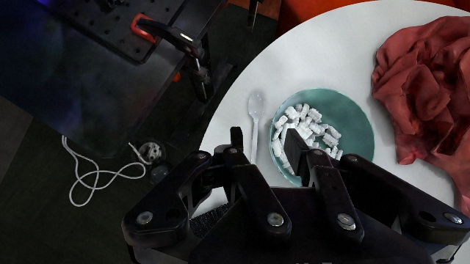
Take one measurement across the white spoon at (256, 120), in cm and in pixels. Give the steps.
Actual size ≈ 12.6 cm
Edge pixels: (256, 90), (256, 158)
Apparent size = 158 - 90 = 68 px
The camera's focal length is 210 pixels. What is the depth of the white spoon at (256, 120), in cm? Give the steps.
Depth = focal length × actual size / apparent size = 210 × 12.6 / 68 = 38.9 cm
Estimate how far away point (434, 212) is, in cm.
8.6
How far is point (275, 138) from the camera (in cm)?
35.3
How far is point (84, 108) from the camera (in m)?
0.298
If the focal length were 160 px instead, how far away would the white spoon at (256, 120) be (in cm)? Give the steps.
Depth = focal length × actual size / apparent size = 160 × 12.6 / 68 = 29.6 cm
